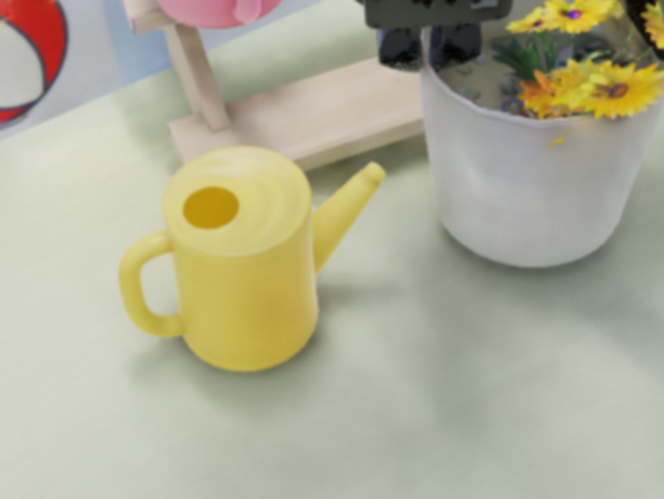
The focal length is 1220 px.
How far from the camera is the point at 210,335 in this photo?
2.636 ft

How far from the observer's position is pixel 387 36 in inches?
27.99

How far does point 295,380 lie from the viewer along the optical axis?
32.22 inches

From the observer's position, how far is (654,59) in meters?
0.810

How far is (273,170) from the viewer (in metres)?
0.785

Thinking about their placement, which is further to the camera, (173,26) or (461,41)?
(173,26)

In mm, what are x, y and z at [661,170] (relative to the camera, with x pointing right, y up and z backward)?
(249, 60, -923)

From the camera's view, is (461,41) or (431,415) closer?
(461,41)

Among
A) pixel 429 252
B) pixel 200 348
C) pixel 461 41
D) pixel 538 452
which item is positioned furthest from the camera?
pixel 429 252

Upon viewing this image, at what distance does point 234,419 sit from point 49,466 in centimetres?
12.1

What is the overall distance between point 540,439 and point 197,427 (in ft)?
0.722

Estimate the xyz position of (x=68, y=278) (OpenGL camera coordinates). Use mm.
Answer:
(-191, -21, -888)

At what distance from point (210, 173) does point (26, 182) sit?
0.763ft

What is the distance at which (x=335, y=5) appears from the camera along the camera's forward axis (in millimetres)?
1074

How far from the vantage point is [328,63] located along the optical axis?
102.5 centimetres

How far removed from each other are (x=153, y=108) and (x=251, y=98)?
10.9 cm

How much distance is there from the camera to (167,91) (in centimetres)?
101.3
